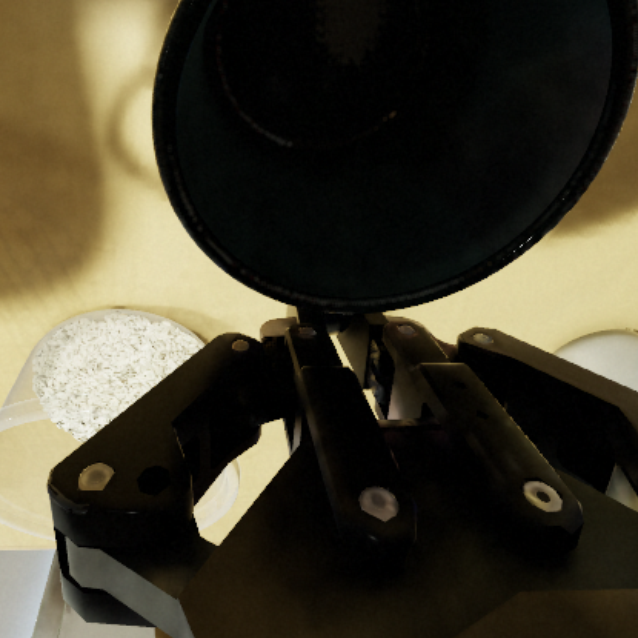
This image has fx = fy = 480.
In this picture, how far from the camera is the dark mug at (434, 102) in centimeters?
16.8

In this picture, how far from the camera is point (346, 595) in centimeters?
7.3

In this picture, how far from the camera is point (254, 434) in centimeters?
12.8

